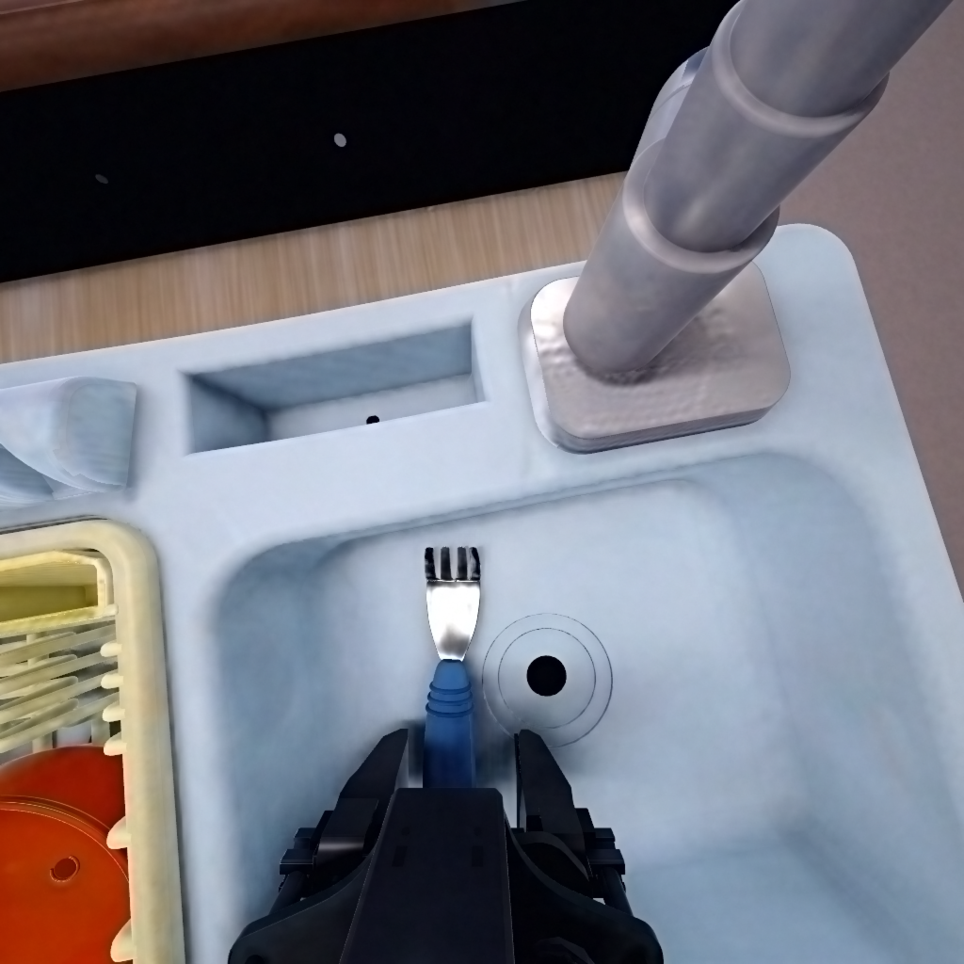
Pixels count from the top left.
(1) Along the viewing direction, how far away is the blue handled fork located at (x=456, y=610)?
A: 0.35 m B: 0.23 m C: 0.15 m
Solution: C: 0.15 m
(2) Is point (x=647, y=793) less than 0.04 m from where the fingers end?
A: No B: Yes
Solution: A: No
(3) Please estimate how far point (x=701, y=548) lies ahead of the gripper tips along its pointing axis.
A: 0.01 m B: 0.02 m
Solution: A: 0.01 m
(4) Gripper-to-blue handled fork located at (x=456, y=610) alignment offset, please.
A: left by 0.00 m; up by 0.06 m B: left by 0.00 m; down by 0.06 m
Solution: A: left by 0.00 m; up by 0.06 m
(5) In the image from the wrist camera, what shift lines the gripper up on point (x=657, y=618)?
A: right by 0.09 m; down by 0.06 m B: left by 0.09 m; up by 0.06 m C: left by 0.09 m; down by 0.06 m D: right by 0.09 m; up by 0.06 m
Solution: D: right by 0.09 m; up by 0.06 m
